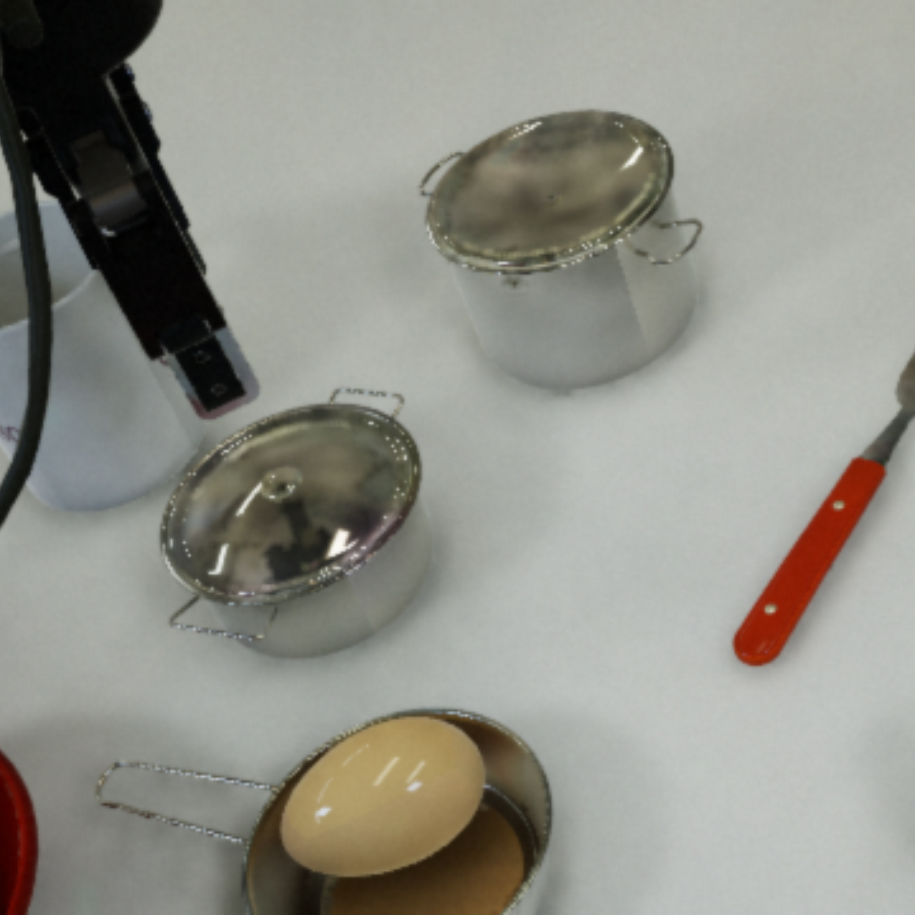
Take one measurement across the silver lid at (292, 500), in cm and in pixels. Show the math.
Real size ≈ 9.1 cm
Opposite edges: (172, 561), (404, 445)
Size in the image = √((404 - 172)² + (561 - 445)²) = 259 px
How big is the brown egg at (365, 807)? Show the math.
Real size ≈ 6.6 cm
Opposite edges: (284, 848), (477, 751)
Size in the image = √((477 - 284)² + (848 - 751)²) = 216 px
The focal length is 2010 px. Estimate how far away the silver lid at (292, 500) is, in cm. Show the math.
Depth = focal length × real size / size in the image = 2010 × 9.1 / 259 = 70.6 cm
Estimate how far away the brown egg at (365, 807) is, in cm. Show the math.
Depth = focal length × real size / size in the image = 2010 × 6.6 / 216 = 61.4 cm
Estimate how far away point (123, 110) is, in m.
0.59
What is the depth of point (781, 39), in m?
0.93
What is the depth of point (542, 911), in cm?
62.4
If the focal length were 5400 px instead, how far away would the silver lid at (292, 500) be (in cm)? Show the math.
Depth = focal length × real size / size in the image = 5400 × 9.1 / 259 = 189.7 cm
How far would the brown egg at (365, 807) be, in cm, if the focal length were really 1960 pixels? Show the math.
Depth = focal length × real size / size in the image = 1960 × 6.6 / 216 = 59.9 cm
